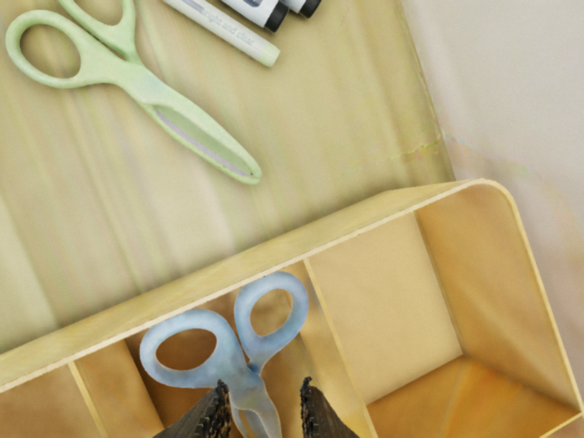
- the green highlighter pen seen at (262, 49)/the blue scissors seen at (245, 379) farther from lens: the green highlighter pen
- 3D dist the blue scissors seen at (245, 379) to the spot at pixel (149, 225): 9.0 centimeters
- the green highlighter pen seen at (262, 49) to the green scissors seen at (205, 130) dist: 4.8 centimeters
- the spot at pixel (149, 225) depth: 22.6 centimeters
- the green scissors seen at (205, 130) depth estimate: 22.2 centimeters
- depth reading for the spot at pixel (249, 74): 23.5 centimeters
